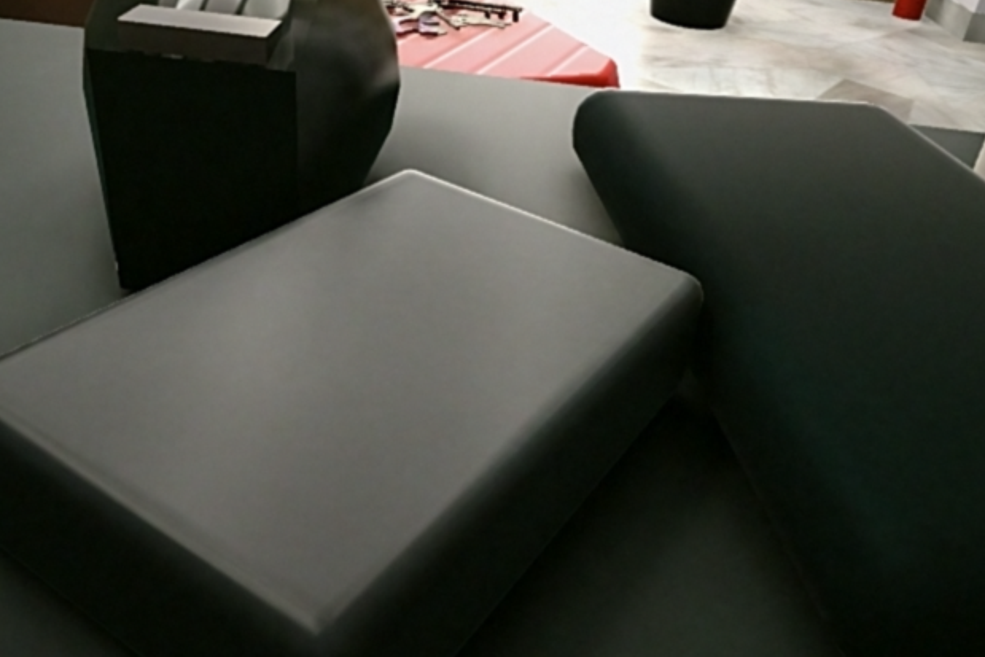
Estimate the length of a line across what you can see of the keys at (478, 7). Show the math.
Real span: about 8.9 cm
Endpoints: (428, 0), (518, 14)
Span in pixels = sqrt((518 - 428)^2 + (14 - 0)^2) = 91 px
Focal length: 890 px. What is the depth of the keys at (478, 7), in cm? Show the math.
Depth = focal length * real span / span in pixels = 890 * 8.9 / 91 = 87.0 cm
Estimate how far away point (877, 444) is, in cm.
11.7
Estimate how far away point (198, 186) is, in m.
0.157
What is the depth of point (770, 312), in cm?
14.4
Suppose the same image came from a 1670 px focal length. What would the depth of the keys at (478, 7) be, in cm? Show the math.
Depth = focal length * real span / span in pixels = 1670 * 8.9 / 91 = 163.3 cm
